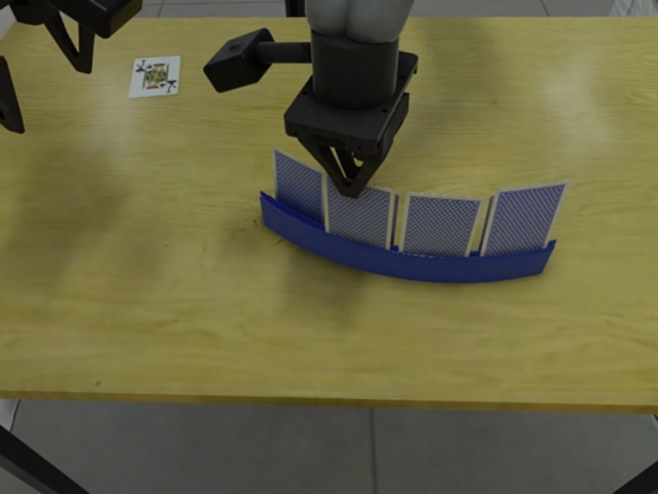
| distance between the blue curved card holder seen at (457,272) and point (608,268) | 15.2 centimetres |
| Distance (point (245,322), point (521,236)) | 25.8 centimetres |
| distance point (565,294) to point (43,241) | 51.9 centimetres |
